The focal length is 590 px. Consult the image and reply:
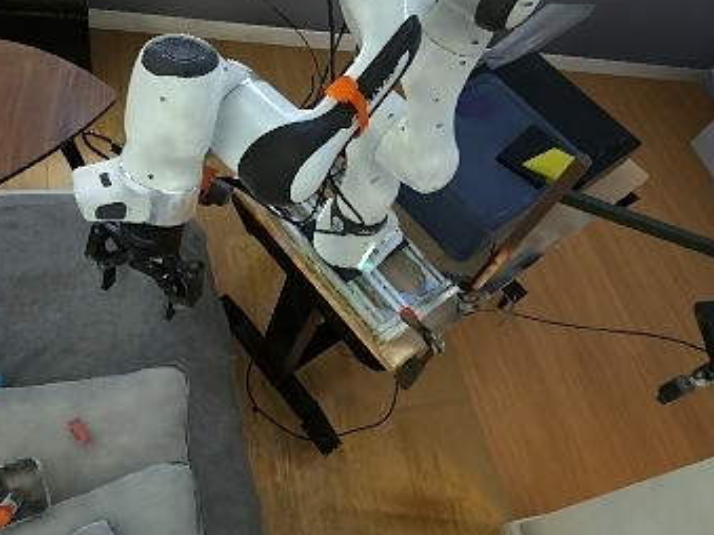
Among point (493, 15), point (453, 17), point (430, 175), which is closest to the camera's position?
point (493, 15)

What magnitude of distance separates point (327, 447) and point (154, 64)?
1421 mm

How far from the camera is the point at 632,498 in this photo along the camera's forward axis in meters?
1.457

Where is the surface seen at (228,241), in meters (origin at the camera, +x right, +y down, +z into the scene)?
(-0.501, -0.095, 2.233)

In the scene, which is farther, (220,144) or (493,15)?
(493,15)

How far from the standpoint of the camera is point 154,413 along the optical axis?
3.605 feet

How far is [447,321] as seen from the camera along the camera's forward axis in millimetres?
1369

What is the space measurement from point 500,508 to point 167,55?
6.160ft

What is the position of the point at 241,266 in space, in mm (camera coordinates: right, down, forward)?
(-444, 2, 2186)

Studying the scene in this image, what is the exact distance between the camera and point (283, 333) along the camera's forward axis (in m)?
1.575

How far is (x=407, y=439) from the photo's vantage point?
6.587ft

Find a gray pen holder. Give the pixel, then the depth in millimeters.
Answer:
[17,470], 955 millimeters

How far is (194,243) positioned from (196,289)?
0.994m

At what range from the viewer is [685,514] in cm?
133.0

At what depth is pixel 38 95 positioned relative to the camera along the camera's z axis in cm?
106.2

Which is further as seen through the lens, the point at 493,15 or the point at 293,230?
the point at 293,230

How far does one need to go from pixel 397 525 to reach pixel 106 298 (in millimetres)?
1145

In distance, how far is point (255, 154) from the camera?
59.0 cm
